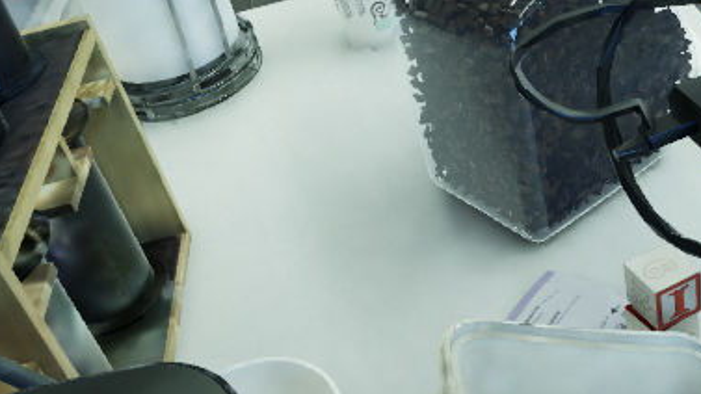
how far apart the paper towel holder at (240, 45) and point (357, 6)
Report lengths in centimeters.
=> approx. 12.8 centimetres
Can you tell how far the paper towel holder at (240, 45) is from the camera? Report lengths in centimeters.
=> approx. 93.8 centimetres
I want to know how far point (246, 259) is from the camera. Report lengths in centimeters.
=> approx. 71.2 centimetres
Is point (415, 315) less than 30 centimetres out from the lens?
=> nope
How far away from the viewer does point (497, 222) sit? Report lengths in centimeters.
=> approx. 67.0 centimetres
